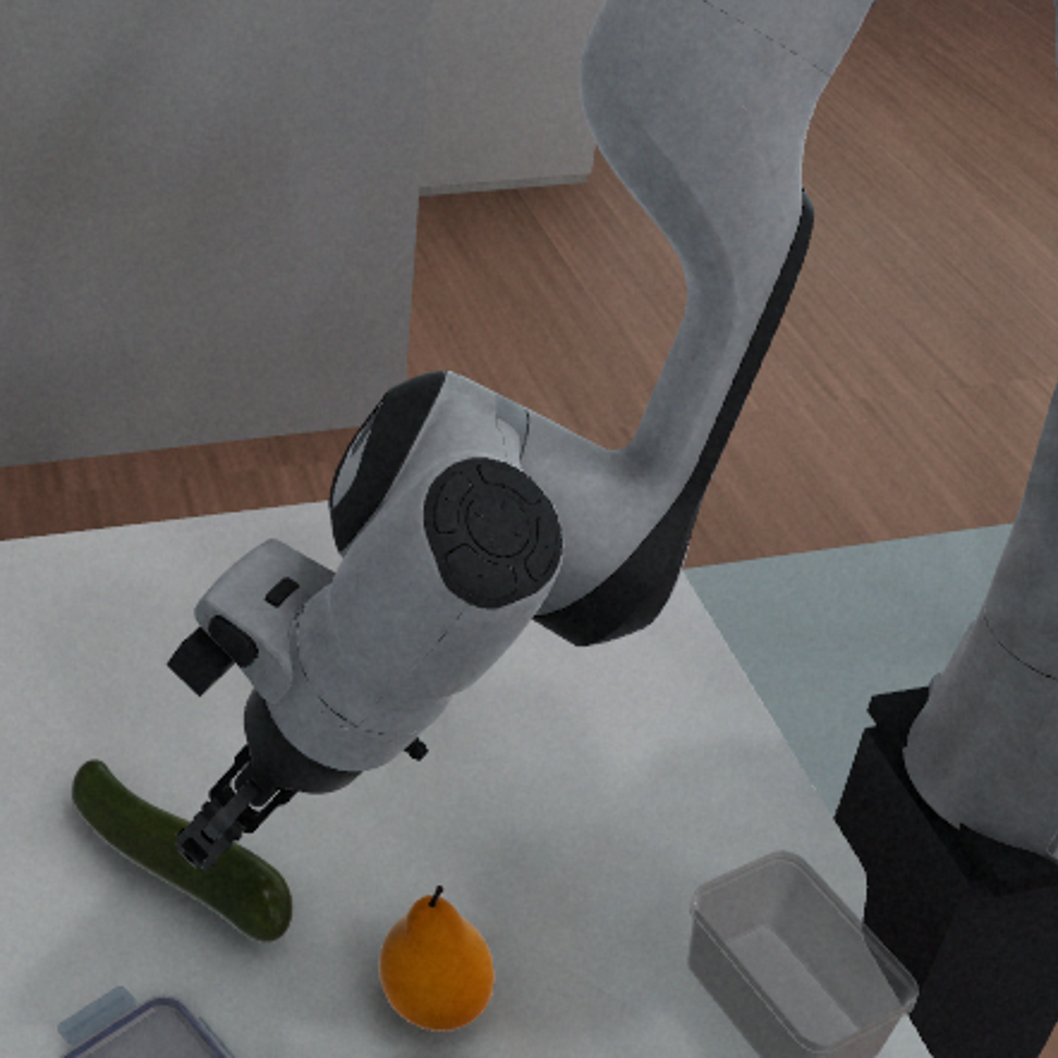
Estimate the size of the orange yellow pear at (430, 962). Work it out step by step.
Real span ≈ 7.1 cm
Edges: (397, 921), (476, 1019)
Span in pixels = √((476 − 397)² + (1019 − 921)²) = 126 px
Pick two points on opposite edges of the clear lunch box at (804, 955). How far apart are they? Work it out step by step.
Real span ≈ 9.6 cm
Edges: (732, 1022), (852, 912)
Span in pixels = √((852 − 732)² + (1022 − 912)²) = 163 px
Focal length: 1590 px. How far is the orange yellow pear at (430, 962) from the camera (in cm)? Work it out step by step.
Distance from the camera = focal length × real span ÷ span in pixels = 1590 × 7.1 ÷ 126 = 89.6 cm
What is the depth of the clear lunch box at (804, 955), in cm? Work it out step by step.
Distance from the camera = focal length × real span ÷ span in pixels = 1590 × 9.6 ÷ 163 = 93.6 cm
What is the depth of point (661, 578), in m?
0.796
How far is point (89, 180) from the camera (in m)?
2.221
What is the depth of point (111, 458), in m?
2.510
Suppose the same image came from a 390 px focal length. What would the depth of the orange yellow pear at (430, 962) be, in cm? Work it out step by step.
Distance from the camera = focal length × real span ÷ span in pixels = 390 × 7.1 ÷ 126 = 22.0 cm
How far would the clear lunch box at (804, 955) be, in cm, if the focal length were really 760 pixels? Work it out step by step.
Distance from the camera = focal length × real span ÷ span in pixels = 760 × 9.6 ÷ 163 = 44.8 cm
